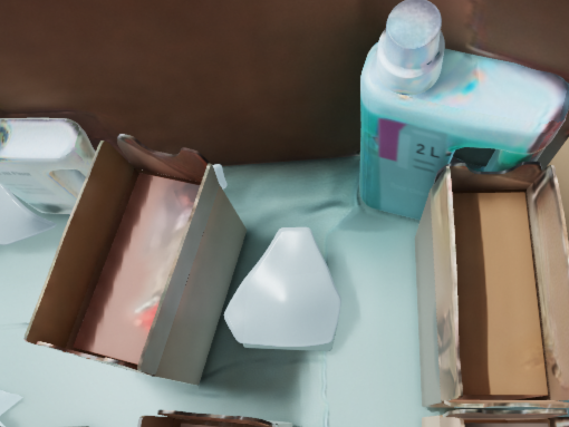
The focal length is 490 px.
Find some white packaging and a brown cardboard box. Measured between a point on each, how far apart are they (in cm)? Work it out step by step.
White packaging: at (290, 282), depth ~ 57.4 cm
Brown cardboard box: at (182, 301), depth ~ 49.6 cm
Difference in the image plane ~ 10.7 cm
Depth difference = 57.4 - 49.6 = 7.8 cm
Total distance = sqrt(difference in the image plane**2 + depth difference**2) = sqrt(10.7**2 + 7.8**2) = 13.2 cm
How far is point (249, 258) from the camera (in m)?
0.65
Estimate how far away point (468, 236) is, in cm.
48.5
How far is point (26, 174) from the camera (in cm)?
56.9
